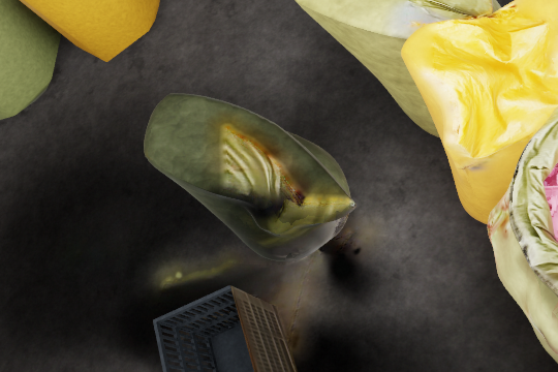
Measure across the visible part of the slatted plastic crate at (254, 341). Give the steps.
Real size ≈ 39.8 cm
Edge pixels: (153, 328), (283, 328)
Apparent size = 283 - 153 = 130 px
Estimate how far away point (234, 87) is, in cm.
235.3
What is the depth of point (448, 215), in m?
1.870
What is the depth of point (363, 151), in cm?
205.4
